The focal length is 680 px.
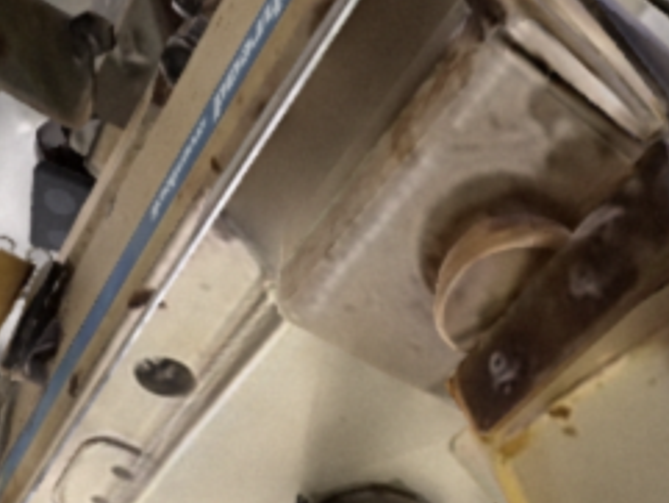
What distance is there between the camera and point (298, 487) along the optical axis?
138mm

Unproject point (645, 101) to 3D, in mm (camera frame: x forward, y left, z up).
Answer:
(68, -33, 16)

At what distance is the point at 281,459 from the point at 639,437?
0.08 m

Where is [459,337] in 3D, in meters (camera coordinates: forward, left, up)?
(0.077, -0.015, -0.010)

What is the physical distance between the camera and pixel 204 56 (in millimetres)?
114

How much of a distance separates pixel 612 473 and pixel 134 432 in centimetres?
9.2

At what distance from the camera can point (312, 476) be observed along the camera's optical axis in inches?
5.32

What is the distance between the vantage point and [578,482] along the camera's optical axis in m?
0.07

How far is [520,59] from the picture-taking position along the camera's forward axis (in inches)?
2.50

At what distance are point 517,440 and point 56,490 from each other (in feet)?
0.34

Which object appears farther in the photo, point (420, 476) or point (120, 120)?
point (120, 120)

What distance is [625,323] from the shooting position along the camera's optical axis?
0.234 feet

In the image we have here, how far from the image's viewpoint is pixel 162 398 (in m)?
0.12

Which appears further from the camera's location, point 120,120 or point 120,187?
point 120,120

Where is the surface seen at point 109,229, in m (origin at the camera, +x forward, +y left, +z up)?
(0.137, 0.043, 0.004)

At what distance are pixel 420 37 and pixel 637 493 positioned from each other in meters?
0.06

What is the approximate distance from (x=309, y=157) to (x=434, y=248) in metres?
0.02

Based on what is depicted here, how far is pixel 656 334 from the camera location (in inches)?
2.71

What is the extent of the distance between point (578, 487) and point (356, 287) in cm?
3.4

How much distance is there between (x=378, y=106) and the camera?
8.6 cm
